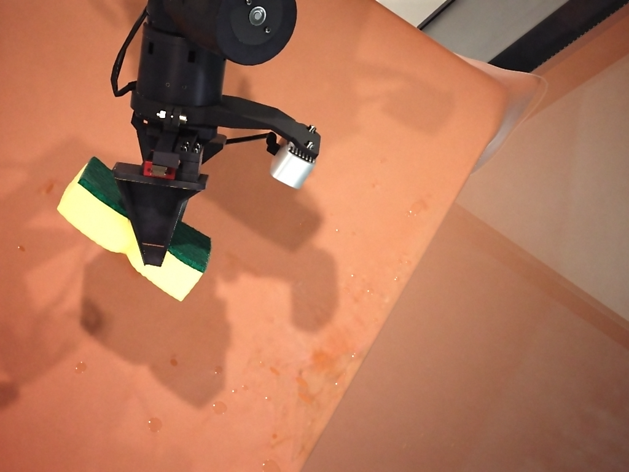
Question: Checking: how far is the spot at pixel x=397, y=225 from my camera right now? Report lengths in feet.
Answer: 5.1 feet

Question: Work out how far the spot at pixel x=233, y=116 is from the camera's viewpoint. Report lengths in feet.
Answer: 4.1 feet

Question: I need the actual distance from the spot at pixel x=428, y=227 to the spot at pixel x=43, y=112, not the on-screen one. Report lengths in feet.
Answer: 1.1 feet

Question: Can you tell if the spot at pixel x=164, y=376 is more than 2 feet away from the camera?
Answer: yes

